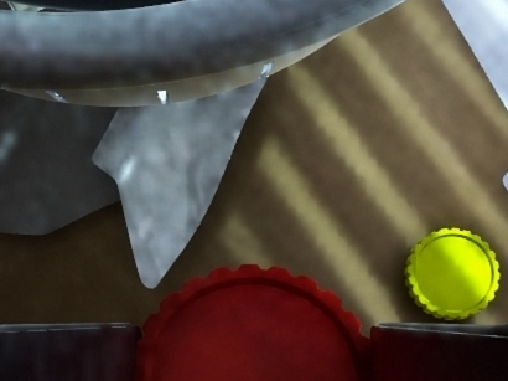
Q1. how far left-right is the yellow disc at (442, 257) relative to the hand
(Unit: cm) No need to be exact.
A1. right 6

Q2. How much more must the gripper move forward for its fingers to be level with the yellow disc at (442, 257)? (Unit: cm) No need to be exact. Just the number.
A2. 15

